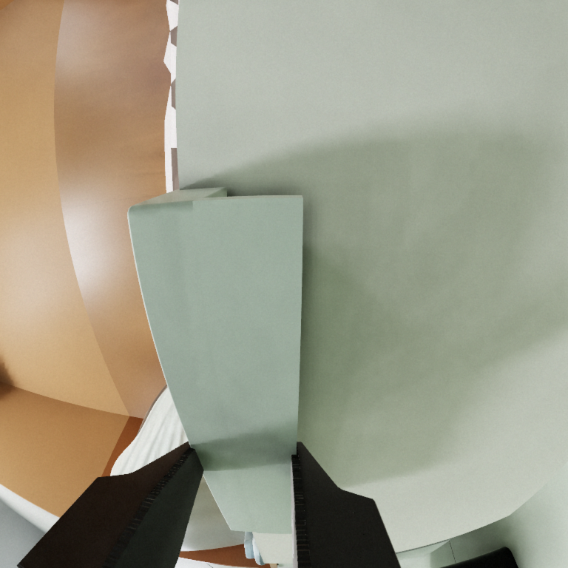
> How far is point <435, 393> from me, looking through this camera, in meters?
about 0.079 meters
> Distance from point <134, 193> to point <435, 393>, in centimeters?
about 76.8 centimeters
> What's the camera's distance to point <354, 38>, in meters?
about 0.041 meters
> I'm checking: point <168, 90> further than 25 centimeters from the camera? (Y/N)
Y
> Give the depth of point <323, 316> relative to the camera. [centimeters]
about 6.6 centimeters
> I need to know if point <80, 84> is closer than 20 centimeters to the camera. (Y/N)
N
